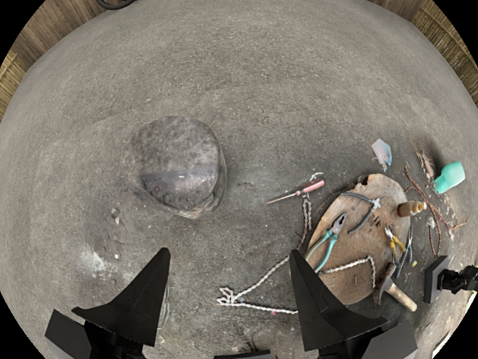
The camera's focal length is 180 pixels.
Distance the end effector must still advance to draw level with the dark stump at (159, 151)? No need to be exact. The dark stump at (159, 151) is 0.24 metres ahead.
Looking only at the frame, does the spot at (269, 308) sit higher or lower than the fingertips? The spot at (269, 308) is lower in the frame.
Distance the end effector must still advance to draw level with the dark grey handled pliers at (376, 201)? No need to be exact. The dark grey handled pliers at (376, 201) is 0.21 metres ahead.
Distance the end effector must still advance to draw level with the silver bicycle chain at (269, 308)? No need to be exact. The silver bicycle chain at (269, 308) is 0.06 metres ahead.
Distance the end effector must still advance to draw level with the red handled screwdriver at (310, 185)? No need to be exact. The red handled screwdriver at (310, 185) is 0.28 metres ahead.
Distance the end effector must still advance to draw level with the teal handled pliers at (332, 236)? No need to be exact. The teal handled pliers at (332, 236) is 0.15 metres ahead.
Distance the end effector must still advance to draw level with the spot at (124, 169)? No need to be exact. The spot at (124, 169) is 0.22 metres ahead.
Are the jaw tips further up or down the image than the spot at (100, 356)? In the image, the jaw tips appear further up.
